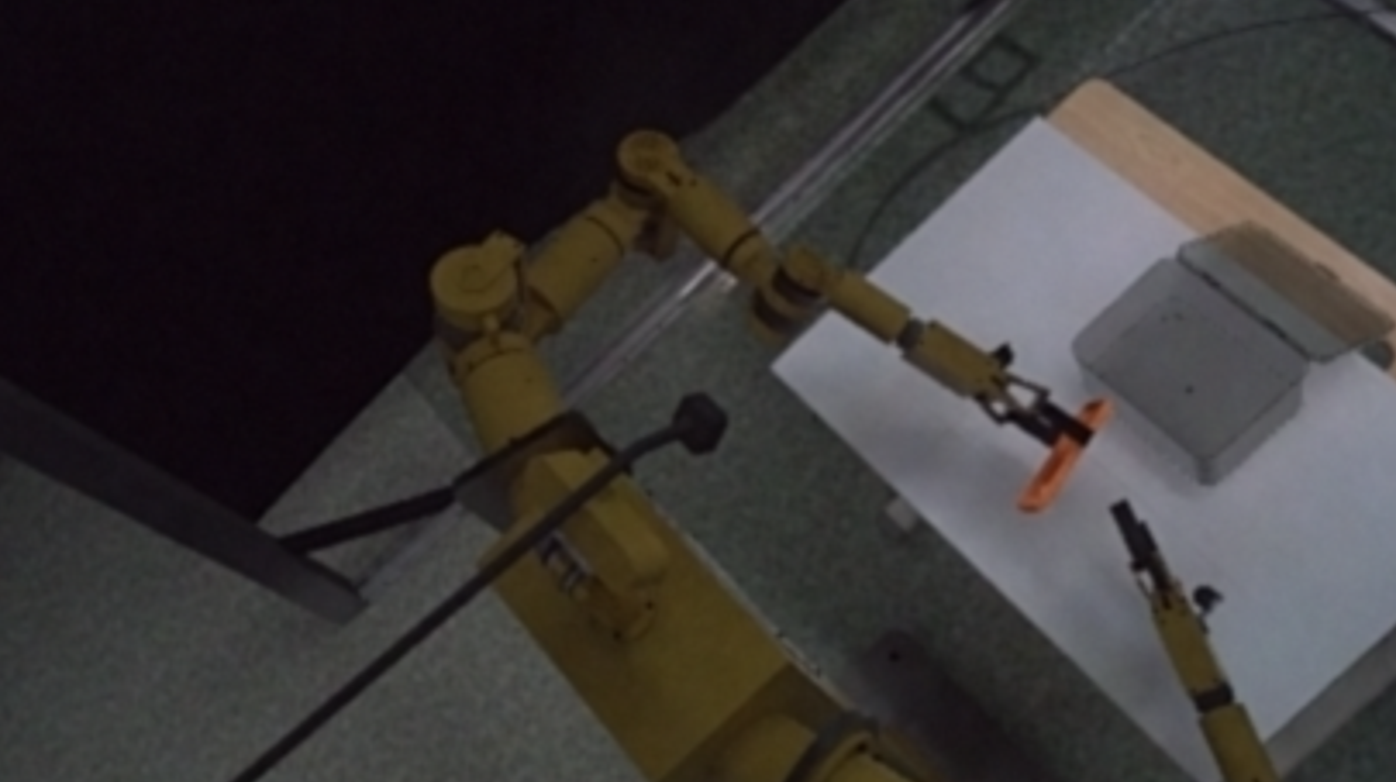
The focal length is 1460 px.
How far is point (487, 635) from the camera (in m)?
2.814
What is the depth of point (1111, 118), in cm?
197.5
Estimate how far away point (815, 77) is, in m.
2.908
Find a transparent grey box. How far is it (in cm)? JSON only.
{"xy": [1208, 401], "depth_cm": 179.4}
